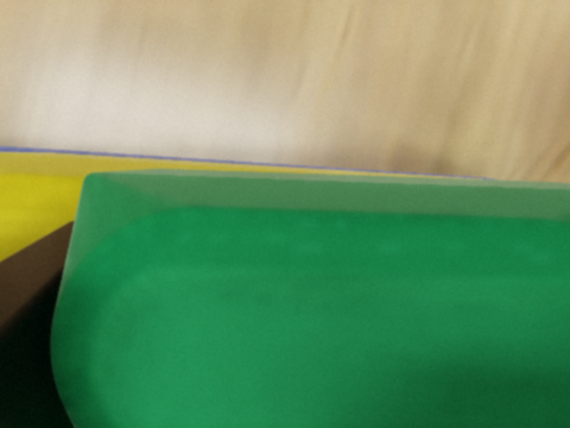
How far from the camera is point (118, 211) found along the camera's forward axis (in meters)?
0.08

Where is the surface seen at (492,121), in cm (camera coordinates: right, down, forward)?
(5.0, -2.2, 20.3)

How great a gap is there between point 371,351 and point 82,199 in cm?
3.7

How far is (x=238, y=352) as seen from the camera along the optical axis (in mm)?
75

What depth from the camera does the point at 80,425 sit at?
0.261 feet

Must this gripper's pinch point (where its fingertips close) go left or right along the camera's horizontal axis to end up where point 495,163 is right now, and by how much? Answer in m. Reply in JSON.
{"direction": "right", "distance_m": 0.044}

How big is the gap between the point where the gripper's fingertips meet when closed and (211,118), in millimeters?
105

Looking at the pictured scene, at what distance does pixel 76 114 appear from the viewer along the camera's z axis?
211mm

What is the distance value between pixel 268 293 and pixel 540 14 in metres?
0.15

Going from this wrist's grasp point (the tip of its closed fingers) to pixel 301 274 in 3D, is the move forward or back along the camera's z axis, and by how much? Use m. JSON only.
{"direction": "back", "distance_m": 0.037}

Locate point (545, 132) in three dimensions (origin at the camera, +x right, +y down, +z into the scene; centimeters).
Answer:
(6.3, -2.0, 20.2)

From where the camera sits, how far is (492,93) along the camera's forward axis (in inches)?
7.98

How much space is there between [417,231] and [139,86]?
0.14 metres

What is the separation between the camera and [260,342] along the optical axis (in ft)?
0.24

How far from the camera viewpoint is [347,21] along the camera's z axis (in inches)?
8.02

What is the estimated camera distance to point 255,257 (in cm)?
7.5

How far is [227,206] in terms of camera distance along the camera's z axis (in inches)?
3.12

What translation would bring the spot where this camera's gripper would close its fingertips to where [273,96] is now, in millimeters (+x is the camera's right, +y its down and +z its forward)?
(-10, -35, 96)

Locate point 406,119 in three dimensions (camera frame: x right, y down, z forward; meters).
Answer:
(0.030, -0.023, 0.205)

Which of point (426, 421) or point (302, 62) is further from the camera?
point (302, 62)

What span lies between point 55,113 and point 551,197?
152 mm

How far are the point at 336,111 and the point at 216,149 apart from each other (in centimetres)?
3.1

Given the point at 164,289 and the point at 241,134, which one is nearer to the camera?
the point at 164,289

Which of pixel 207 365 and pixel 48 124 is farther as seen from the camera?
pixel 48 124
